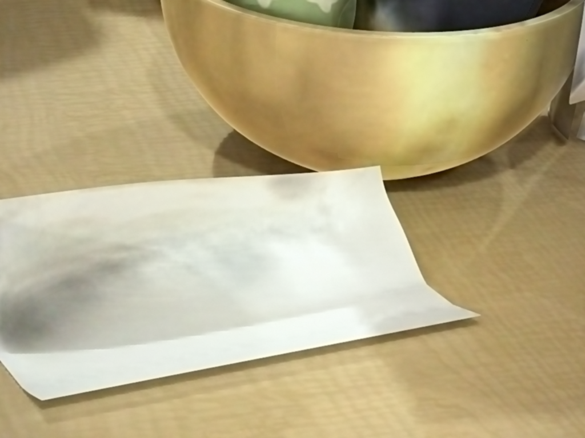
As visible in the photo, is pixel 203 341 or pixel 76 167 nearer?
pixel 203 341

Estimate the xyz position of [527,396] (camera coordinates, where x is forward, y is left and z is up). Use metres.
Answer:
(1.030, -0.122, -0.092)

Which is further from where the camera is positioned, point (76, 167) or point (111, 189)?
point (76, 167)

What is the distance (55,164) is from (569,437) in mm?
425

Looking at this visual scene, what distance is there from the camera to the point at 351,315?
3.609 feet

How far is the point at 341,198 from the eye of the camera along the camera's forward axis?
3.743ft

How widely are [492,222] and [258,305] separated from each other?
18.9cm

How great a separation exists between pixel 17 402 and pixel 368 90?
0.294 metres

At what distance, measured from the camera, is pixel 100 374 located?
3.368 feet

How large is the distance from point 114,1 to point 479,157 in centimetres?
38.5

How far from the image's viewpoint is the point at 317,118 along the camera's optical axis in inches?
46.45

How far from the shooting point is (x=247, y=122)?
1.220 m

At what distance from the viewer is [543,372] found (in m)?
1.053

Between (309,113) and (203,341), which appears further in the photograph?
(309,113)

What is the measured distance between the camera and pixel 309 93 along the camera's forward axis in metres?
1.168

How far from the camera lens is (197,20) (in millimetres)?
1195

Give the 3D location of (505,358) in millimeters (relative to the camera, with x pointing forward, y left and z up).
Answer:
(1066, -114, -75)

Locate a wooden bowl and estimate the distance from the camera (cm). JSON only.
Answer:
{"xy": [298, 97], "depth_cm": 117.3}
